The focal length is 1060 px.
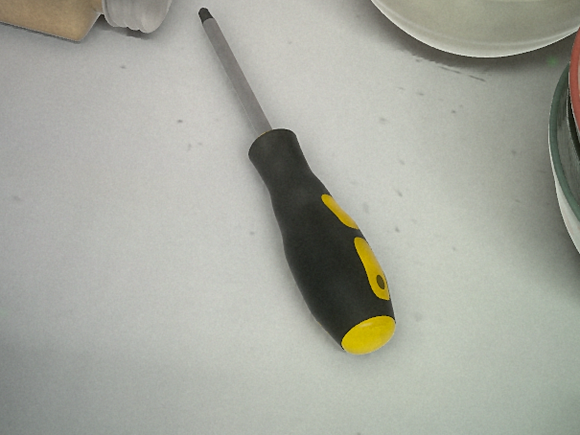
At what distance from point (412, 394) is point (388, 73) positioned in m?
0.130

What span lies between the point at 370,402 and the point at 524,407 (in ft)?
0.158

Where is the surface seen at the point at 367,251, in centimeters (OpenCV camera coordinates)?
(2.4, 1.1, 33.5)

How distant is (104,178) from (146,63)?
0.178 ft

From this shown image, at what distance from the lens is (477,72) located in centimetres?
40.5

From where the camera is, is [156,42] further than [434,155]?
Yes

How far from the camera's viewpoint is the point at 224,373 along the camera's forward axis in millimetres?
337

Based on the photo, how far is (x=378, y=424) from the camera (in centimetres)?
32.9

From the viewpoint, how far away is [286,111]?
39.4 centimetres

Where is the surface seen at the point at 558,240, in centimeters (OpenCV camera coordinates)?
(9.2, 0.8, 36.5)

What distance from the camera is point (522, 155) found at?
38.4 centimetres

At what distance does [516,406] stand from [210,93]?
0.160m

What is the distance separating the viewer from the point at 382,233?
36.6cm

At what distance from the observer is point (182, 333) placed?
0.345 metres

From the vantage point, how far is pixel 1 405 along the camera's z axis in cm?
33.1

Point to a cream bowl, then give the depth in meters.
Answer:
[462,17], 0.351 meters

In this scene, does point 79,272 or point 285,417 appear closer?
point 285,417

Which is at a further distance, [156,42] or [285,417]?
[156,42]
